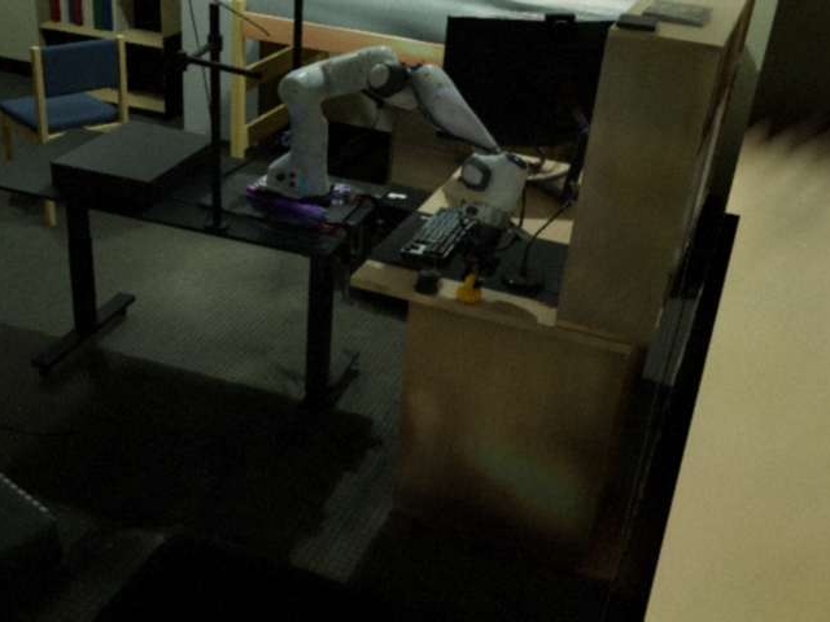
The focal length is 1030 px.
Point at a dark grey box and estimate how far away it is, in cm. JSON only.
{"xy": [136, 174], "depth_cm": 321.8}
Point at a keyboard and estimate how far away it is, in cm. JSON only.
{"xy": [446, 220], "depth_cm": 311.8}
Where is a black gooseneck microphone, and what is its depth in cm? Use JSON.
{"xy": [521, 275], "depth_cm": 283.3}
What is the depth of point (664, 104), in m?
2.313
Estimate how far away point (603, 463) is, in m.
2.821
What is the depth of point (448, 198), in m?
3.362
